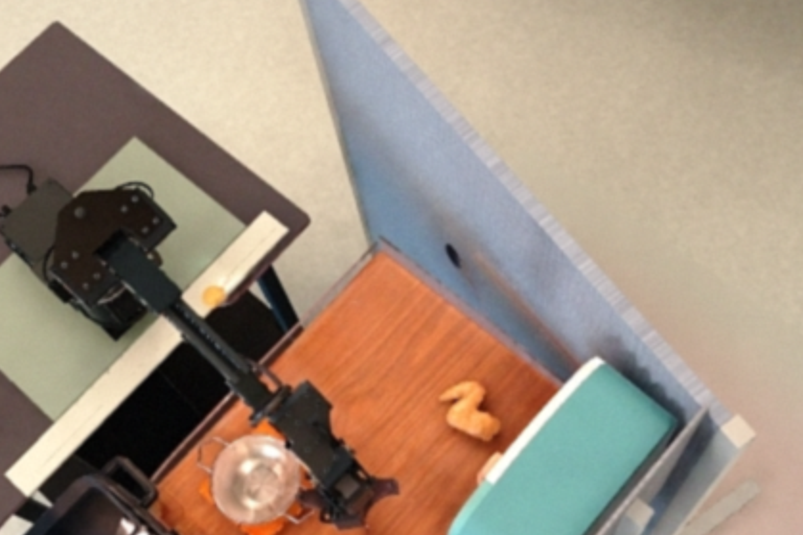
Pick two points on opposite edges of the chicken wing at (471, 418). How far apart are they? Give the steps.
Physical size ≈ 6.7 cm
Opposite edges: (456, 385), (481, 438)
Apparent size = sqrt((481 - 456)^2 + (438 - 385)^2) = 59 px
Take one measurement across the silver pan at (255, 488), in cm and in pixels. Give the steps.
Physical size ≈ 9.8 cm
Opposite edges: (208, 484), (300, 476)
Apparent size = sqrt((300 - 208)^2 + (484 - 476)^2) = 92 px
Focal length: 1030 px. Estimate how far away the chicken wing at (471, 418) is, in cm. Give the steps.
Depth = focal length * physical size / apparent size = 1030 * 6.7 / 59 = 117.0 cm
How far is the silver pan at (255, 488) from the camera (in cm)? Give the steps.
Depth = focal length * physical size / apparent size = 1030 * 9.8 / 92 = 109.7 cm
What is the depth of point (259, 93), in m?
2.131
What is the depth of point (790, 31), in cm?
204.3
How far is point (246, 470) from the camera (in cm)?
113.2
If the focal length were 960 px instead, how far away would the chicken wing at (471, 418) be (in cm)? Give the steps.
Depth = focal length * physical size / apparent size = 960 * 6.7 / 59 = 109.0 cm
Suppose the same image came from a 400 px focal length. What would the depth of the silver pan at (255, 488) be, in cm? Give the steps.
Depth = focal length * physical size / apparent size = 400 * 9.8 / 92 = 42.6 cm
